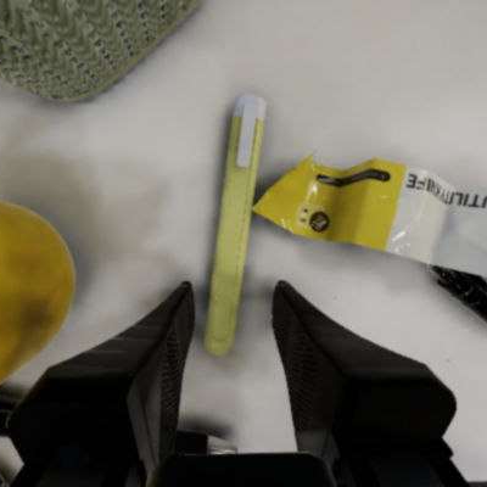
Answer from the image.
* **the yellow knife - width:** 1.4 cm.
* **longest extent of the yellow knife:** 12.2 cm.
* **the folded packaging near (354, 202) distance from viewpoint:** 10.7 cm.
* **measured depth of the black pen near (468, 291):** 11.7 cm.
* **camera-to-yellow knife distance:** 11.2 cm.
